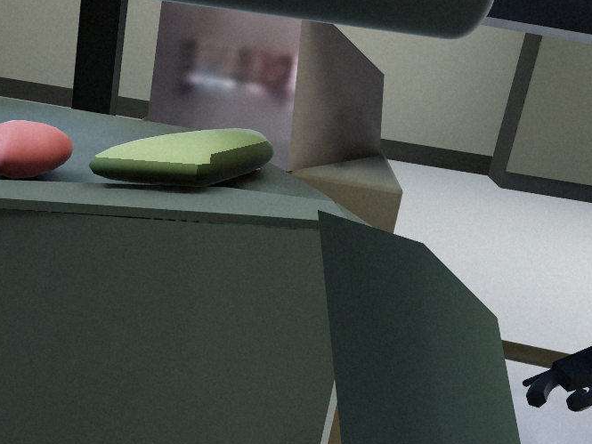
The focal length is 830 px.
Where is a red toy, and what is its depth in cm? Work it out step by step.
Location: (30, 158)
Edge pixels: (22, 120), (22, 177)
Apparent size = 177 - 120 = 57 px
Actual size ≈ 3.0 cm
Distance = focal length × actual size / apparent size = 830 × 3.0 / 57 = 43.7 cm
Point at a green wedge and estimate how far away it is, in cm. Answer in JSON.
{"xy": [209, 149], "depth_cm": 44.9}
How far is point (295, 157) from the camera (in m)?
0.842
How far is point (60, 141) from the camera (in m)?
0.444
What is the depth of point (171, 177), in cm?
43.3
